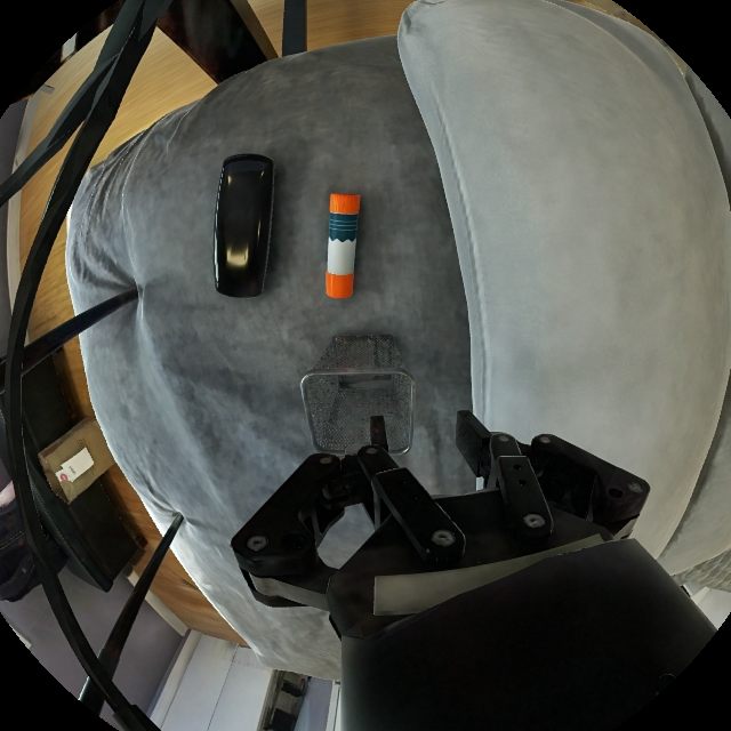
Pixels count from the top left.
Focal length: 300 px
Operator: I'm wondering how far the brown package at x=64, y=457 is from the glue stick at x=345, y=221. Measure in mm.
Robot: 1372 mm
Operator: I'm wondering how far the grey mesh cup at x=363, y=370 is from the black case at x=239, y=252. Measure in mm.
Robot: 179 mm
Operator: I'm wondering how far point x=567, y=400 is from point x=546, y=450. Measure in mm.
Robot: 74 mm
Operator: I'm wondering how far point x=492, y=276 is from point x=476, y=376. Measure in mm.
Robot: 83 mm
Operator: I'm wondering how far point x=471, y=554 is from point x=555, y=224. Measure in mm.
Robot: 154 mm
Operator: Quick one: the brown package at x=64, y=457 nearer the lens than the glue stick at x=345, y=221? True or false?
Robot: False
Operator: Camera-to-point x=555, y=224 range, in mm?
Robot: 125 mm
